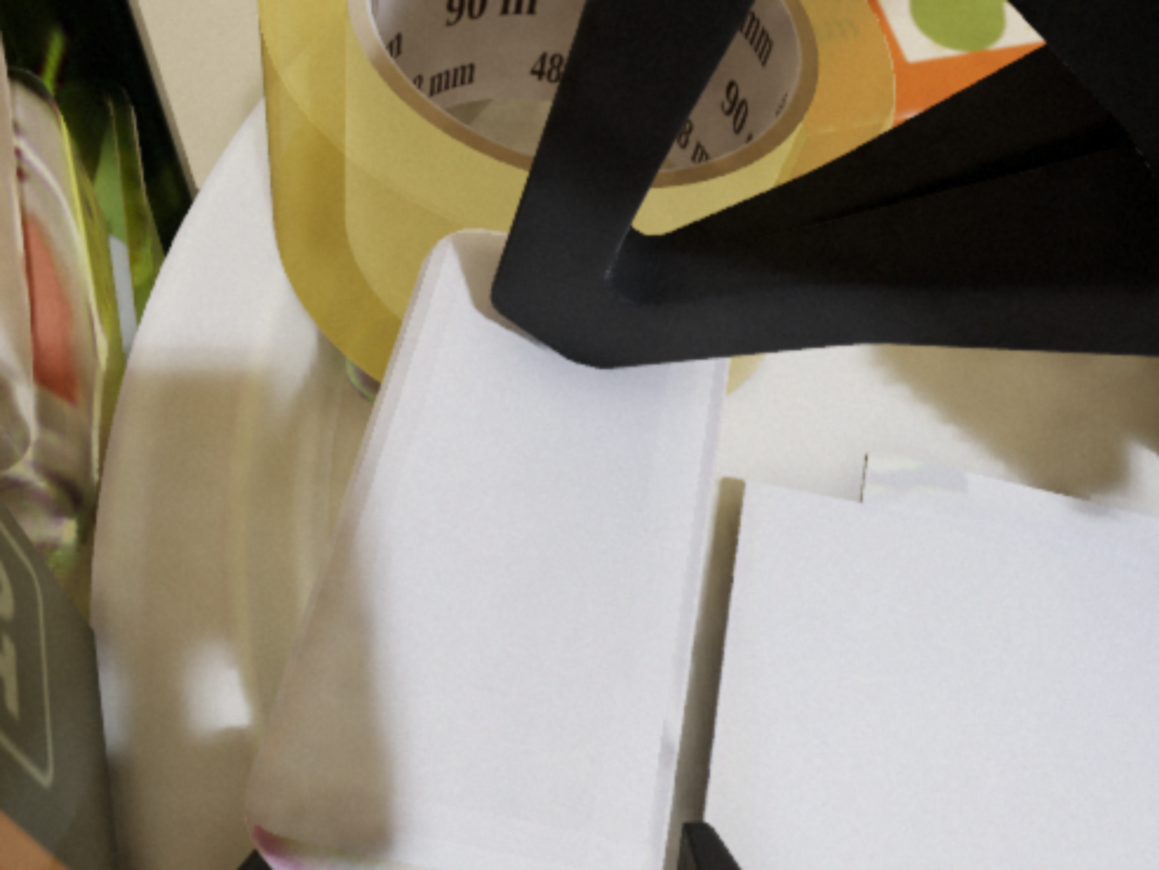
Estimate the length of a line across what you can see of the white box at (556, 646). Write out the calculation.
True size ≈ 3.8 cm
Endpoints: (319, 566), (686, 690)
Size in pixels = √((686 - 319)² + (690 - 566)²) = 387 px
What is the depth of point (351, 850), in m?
0.09
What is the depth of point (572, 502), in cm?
11.0
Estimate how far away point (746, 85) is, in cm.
20.8
